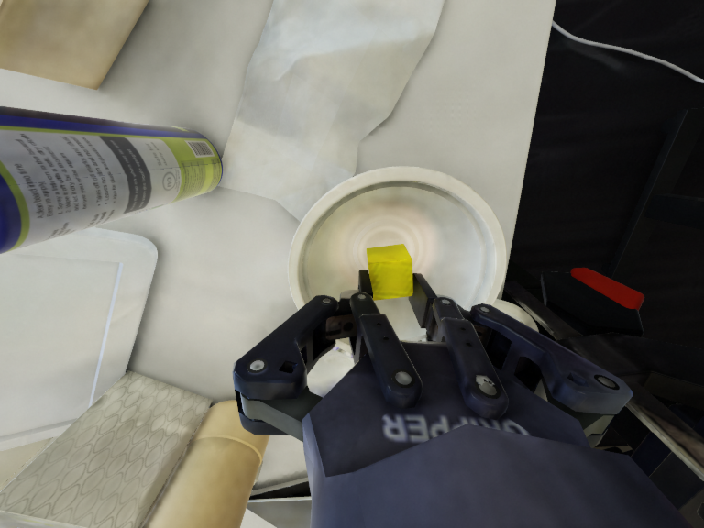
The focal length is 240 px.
(1) From where this photo was taken, how far away is the point at (664, 101)?
Solution: about 78.1 cm
(2) Which would the camera see as farther away: the point at (323, 83) or the spray bottle at (90, 170)?
Solution: the point at (323, 83)
(3) Depth-wise, how much farther is the point at (219, 348) than the point at (54, 13)?
Solution: about 16.0 cm
(4) Range to the yellow cube at (384, 285)?
Solution: about 16.2 cm
(5) Taking depth into account, what's the distance between the spray bottle at (90, 170) and the yellow cube at (384, 285)?
Solution: about 15.4 cm
